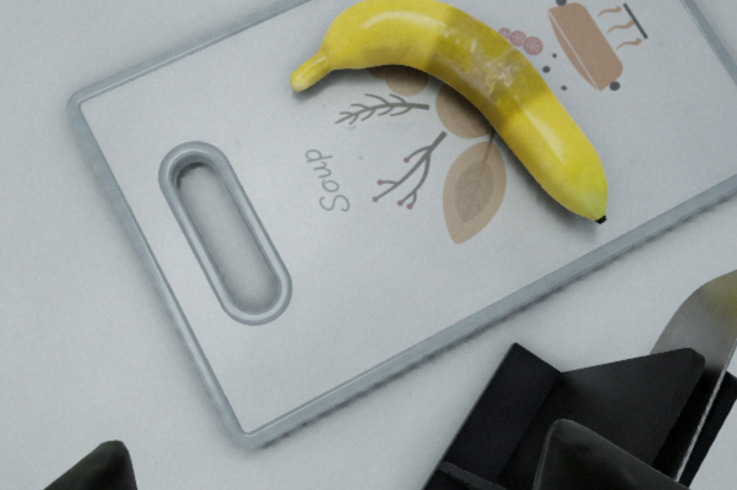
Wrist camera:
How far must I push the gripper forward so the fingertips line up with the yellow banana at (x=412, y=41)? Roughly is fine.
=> 25 cm more.
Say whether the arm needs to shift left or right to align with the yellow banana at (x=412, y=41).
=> I'd say right.
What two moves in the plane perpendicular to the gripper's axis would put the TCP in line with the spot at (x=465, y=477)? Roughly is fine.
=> Aligning the claw with the spot at (x=465, y=477) in gripper coordinates takes 7 cm to the right and 10 cm down.
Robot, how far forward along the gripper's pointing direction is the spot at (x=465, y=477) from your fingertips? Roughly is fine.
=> 14 cm ahead.
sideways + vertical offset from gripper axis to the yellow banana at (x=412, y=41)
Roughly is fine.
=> It's 5 cm to the right and 10 cm up.
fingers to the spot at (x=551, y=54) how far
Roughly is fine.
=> The spot at (x=551, y=54) is 33 cm away.
